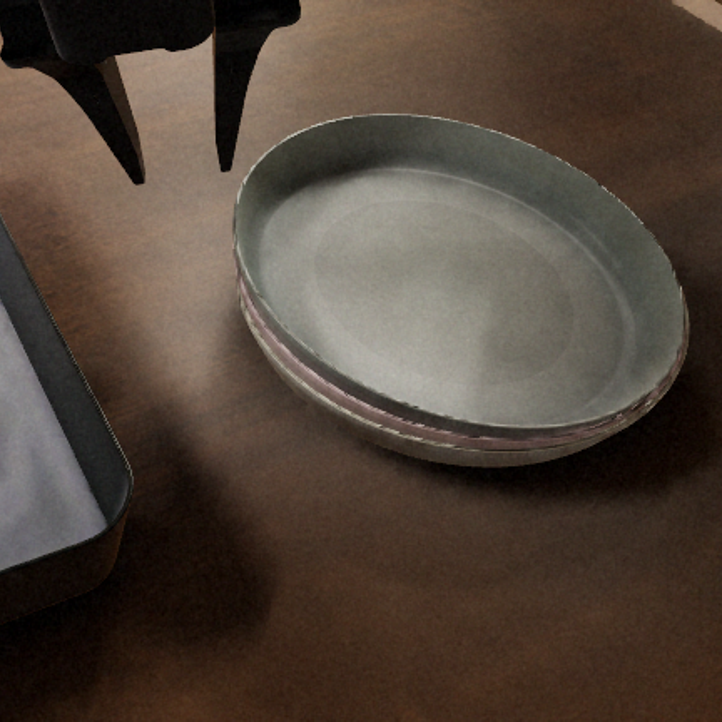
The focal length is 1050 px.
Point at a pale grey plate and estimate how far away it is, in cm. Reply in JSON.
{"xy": [422, 221], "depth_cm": 46.5}
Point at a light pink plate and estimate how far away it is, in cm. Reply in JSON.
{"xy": [311, 376], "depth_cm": 38.1}
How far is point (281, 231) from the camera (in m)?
0.45
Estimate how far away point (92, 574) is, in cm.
33.8
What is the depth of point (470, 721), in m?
0.33
